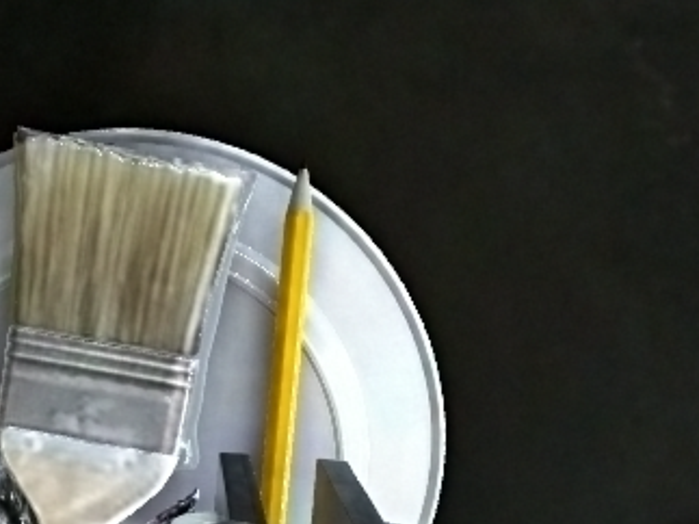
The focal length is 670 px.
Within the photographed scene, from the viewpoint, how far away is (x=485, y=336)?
0.218 metres

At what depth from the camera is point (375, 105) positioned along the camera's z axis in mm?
201

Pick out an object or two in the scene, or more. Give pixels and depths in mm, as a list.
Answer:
- yellow pencil (293, 328): 181 mm
- paint brush (85, 215): 158 mm

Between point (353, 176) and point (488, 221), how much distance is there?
0.136 feet

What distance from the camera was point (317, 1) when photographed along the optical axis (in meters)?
0.193

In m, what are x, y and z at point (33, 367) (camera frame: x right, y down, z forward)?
(-0.081, 0.027, 0.157)

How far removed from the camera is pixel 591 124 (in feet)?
0.716

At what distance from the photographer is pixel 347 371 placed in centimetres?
19.7

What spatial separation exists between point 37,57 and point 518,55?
0.446 ft

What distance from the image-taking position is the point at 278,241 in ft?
0.626

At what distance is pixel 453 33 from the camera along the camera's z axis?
204 mm

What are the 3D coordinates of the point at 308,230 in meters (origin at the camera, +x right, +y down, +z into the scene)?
(-0.013, -0.008, 0.179)

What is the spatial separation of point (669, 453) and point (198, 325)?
0.504ft

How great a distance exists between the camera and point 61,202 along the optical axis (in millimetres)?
156
